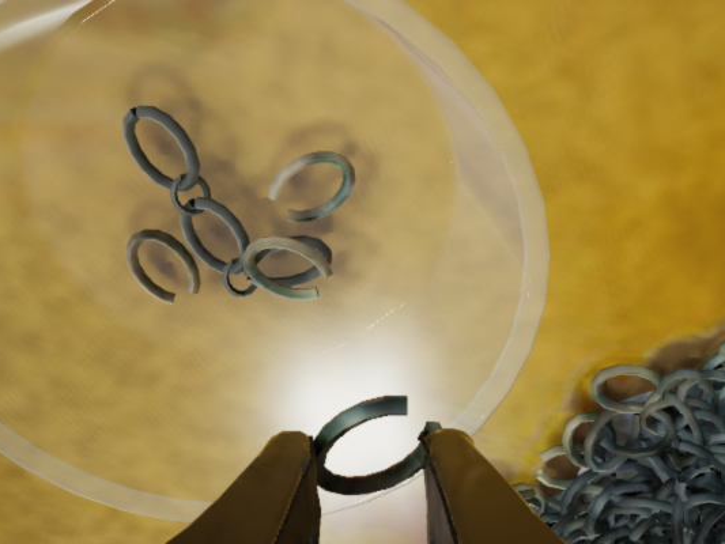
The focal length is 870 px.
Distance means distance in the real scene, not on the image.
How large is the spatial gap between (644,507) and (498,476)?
0.463ft

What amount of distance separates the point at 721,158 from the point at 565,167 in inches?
1.31

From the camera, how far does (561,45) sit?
17.1 cm

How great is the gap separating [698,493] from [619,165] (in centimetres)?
9.0

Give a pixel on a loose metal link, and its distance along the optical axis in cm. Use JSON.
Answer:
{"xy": [344, 488], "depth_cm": 11.5}

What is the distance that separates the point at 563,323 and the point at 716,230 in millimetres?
40

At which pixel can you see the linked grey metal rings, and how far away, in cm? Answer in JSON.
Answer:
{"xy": [181, 138], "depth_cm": 17.2}

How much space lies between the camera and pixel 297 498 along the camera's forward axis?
88 mm

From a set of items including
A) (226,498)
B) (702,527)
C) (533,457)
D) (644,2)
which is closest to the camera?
(226,498)

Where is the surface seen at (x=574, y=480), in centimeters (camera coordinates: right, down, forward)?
(5.6, 5.5, 22.6)

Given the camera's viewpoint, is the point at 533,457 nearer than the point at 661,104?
No

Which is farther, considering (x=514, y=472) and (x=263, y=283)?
(x=514, y=472)

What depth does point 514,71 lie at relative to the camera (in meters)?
0.174

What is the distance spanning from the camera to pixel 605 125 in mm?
180

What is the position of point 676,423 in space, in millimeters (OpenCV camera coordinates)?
(76, 37, 209)

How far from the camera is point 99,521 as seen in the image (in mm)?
241

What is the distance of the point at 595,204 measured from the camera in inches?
7.45

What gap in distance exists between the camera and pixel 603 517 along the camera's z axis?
0.732 ft

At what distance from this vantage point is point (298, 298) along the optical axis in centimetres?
18.8
